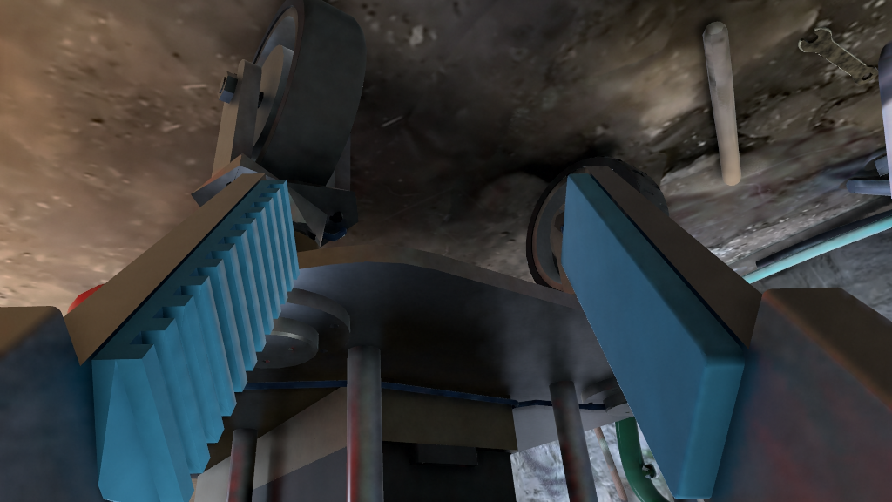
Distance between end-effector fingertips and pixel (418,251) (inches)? 7.8 inches.
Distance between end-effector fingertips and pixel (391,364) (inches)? 13.0 inches.
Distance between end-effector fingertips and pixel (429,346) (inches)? 11.8 inches.
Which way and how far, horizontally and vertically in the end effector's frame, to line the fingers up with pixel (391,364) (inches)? 1.2 inches to the left; 8.3 inches down.
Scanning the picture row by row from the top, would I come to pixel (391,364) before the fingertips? No.
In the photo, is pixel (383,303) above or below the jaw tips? Below.
